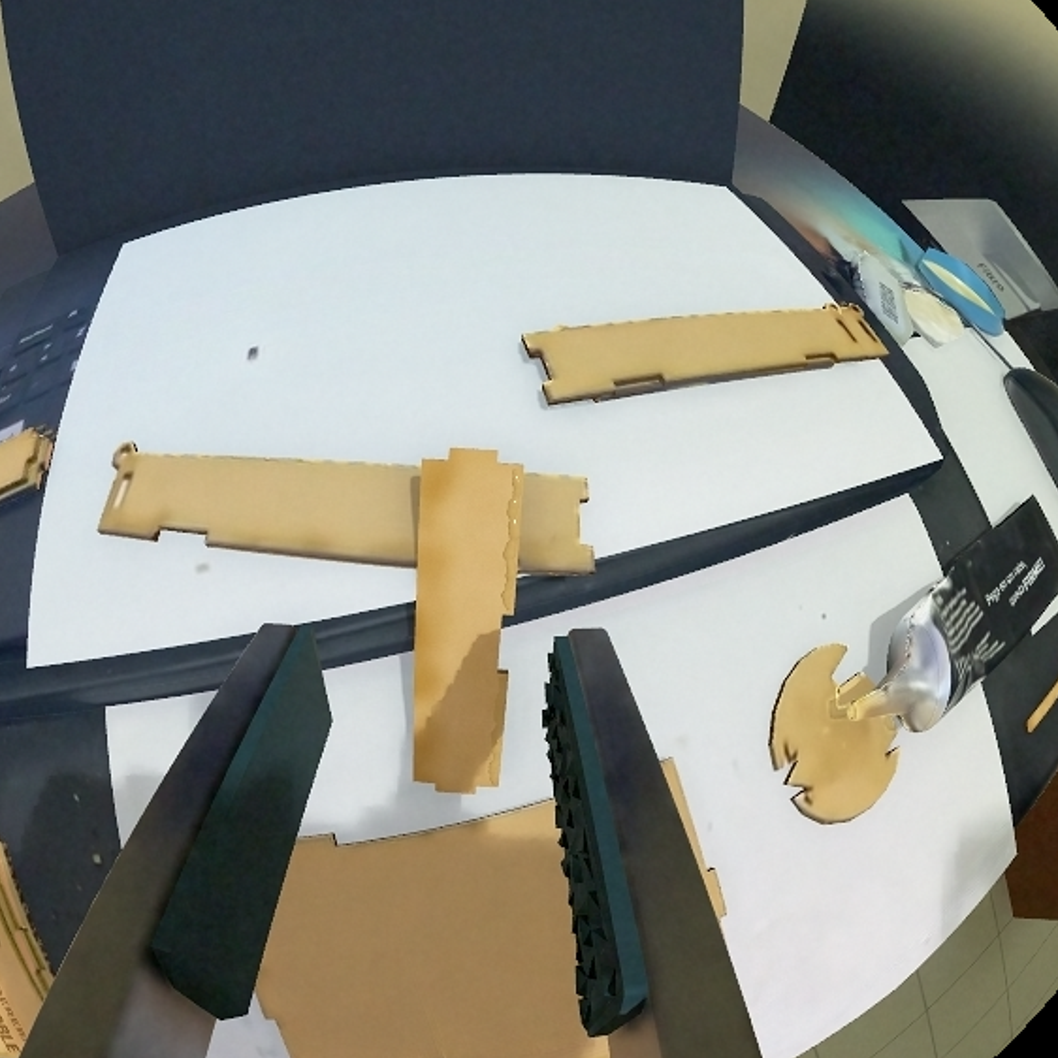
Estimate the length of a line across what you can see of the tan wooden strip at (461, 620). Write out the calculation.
Real size ~ 1.8 cm
Opposite edges: (416, 618), (500, 622)
Size in pixels = sqrt((500 - 416)**2 + (622 - 618)**2) = 84 px
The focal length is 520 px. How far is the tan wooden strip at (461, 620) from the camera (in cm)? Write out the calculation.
Depth = focal length * real size / size in pixels = 520 * 1.8 / 84 = 11.1 cm
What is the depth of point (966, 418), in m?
0.18
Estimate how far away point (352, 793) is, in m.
0.12
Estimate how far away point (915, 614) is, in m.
0.12
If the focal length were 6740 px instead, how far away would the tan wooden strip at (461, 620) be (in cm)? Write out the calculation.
Depth = focal length * real size / size in pixels = 6740 * 1.8 / 84 = 144.4 cm
